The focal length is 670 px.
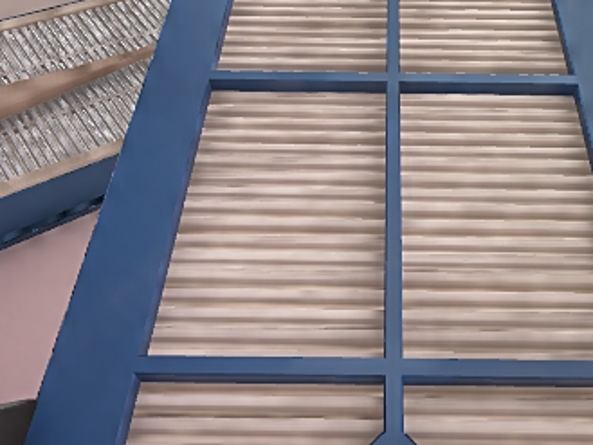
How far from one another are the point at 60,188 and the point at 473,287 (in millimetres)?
153

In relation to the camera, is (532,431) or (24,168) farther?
(24,168)

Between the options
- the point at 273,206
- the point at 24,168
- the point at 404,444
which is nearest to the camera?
the point at 404,444

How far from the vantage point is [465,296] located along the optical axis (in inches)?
3.64

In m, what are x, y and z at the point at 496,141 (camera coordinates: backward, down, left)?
(-0.108, -0.014, -0.034)

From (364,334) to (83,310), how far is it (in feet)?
0.12

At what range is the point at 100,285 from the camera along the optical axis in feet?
0.31

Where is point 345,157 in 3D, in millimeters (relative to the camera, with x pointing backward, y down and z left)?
(-109, -11, -8)

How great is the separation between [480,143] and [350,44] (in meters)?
0.03

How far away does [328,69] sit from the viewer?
12.2 centimetres

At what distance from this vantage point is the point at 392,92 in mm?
111

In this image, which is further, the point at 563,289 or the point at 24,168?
the point at 24,168

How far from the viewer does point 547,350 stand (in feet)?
0.29

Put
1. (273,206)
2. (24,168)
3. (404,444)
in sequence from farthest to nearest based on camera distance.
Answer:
(24,168), (273,206), (404,444)

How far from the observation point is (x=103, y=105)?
0.23m

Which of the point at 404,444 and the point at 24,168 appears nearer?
the point at 404,444

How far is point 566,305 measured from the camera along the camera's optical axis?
3.58 inches

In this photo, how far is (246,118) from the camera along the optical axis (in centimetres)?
11.7

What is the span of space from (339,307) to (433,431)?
0.02 metres

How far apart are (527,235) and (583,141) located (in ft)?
0.07

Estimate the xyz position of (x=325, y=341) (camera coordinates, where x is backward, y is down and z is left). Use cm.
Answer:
(-9.2, 1.6, -0.4)

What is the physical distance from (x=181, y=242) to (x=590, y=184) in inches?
2.52

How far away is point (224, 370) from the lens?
0.285 ft
